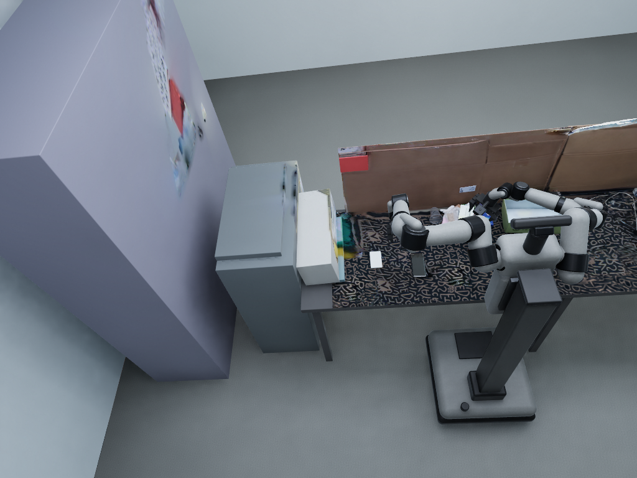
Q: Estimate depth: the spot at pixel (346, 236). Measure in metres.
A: 2.31 meters
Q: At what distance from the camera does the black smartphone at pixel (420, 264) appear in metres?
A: 2.15 meters
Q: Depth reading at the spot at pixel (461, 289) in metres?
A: 2.06 meters
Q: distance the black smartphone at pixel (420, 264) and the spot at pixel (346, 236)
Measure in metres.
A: 0.40 meters
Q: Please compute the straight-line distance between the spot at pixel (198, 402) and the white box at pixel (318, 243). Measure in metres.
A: 1.30 meters
